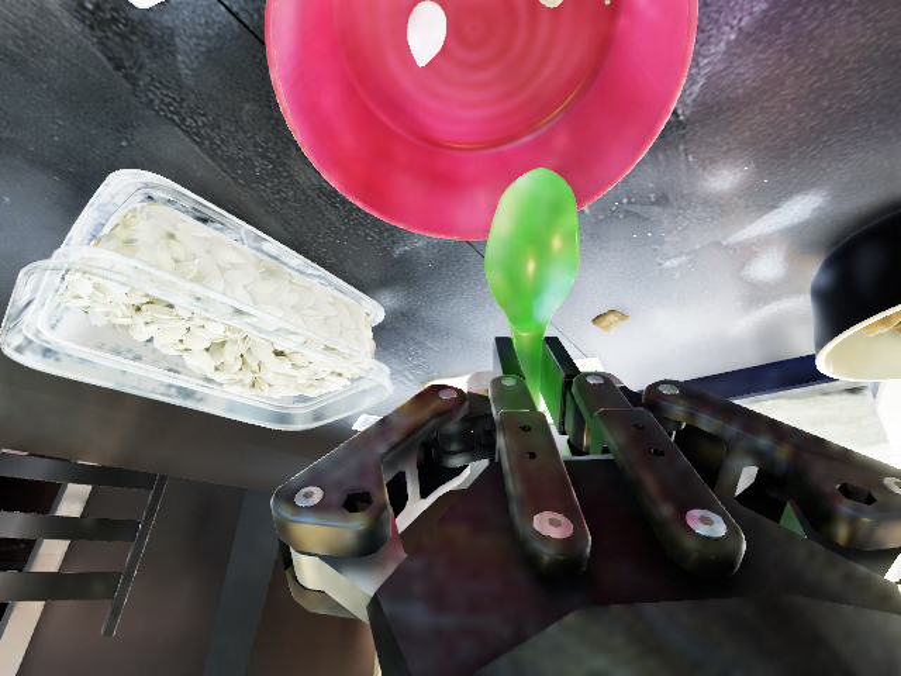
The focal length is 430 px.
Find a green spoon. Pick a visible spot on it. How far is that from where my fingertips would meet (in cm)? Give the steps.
Where the fingertips would meet: pixel (524, 357), depth ≈ 17.1 cm
Green spoon: pixel (528, 240), depth ≈ 15.6 cm
Ahead = object depth - fingertip depth = 15.6 - 17.1 = -1.5 cm
Right of the fingertips ≈ -0.1 cm
Down from the fingertips ≈ -4.3 cm
Straight-line distance = √(ahead² + right² + down²) = √((-1.5)² + (-0.1)² + (-4.3)²) = 4.6 cm
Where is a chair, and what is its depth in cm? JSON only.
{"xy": [106, 475], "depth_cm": 117.4}
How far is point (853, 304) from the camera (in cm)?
20.7
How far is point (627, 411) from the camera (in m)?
0.102
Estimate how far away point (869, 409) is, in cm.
33.9
